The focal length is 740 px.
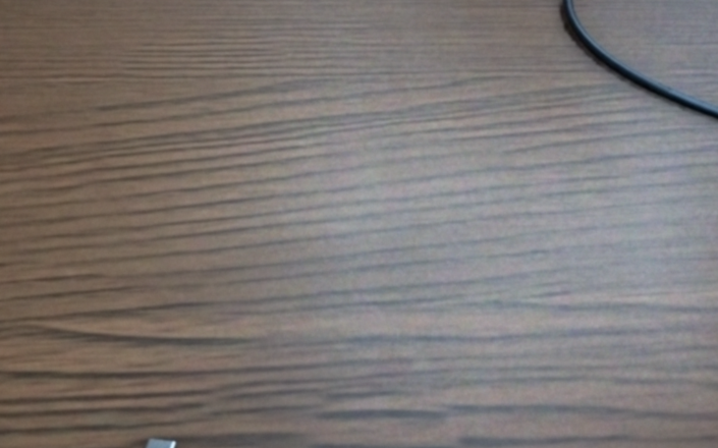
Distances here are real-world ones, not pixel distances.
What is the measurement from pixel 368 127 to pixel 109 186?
0.314 ft

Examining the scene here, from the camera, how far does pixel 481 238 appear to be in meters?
0.24

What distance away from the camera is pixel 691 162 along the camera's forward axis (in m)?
0.28

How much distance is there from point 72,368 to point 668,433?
0.16 m

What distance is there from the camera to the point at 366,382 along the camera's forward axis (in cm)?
20.5

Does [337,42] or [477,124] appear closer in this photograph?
[477,124]

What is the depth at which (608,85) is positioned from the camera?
310 millimetres

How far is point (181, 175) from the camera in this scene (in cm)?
26.2

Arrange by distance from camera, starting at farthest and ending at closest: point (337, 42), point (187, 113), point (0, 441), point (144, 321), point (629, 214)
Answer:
point (337, 42) > point (187, 113) > point (629, 214) > point (144, 321) > point (0, 441)

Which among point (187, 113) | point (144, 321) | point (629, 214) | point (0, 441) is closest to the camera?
point (0, 441)

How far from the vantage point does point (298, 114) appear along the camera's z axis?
288 mm

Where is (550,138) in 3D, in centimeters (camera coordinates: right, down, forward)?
(7.3, -3.3, 28.3)

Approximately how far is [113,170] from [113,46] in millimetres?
80

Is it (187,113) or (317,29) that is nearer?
(187,113)

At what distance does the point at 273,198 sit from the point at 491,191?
2.99 inches

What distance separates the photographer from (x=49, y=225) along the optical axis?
0.24 m

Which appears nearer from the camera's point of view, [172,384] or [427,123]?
[172,384]

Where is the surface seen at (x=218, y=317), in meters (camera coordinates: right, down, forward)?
(-0.041, 0.027, 0.219)

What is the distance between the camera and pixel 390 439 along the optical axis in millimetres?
193

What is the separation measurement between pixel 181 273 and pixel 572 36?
0.21 meters

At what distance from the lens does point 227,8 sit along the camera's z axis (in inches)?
13.46

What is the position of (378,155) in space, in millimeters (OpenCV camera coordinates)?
(7, -25, 273)

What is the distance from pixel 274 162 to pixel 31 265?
86 millimetres
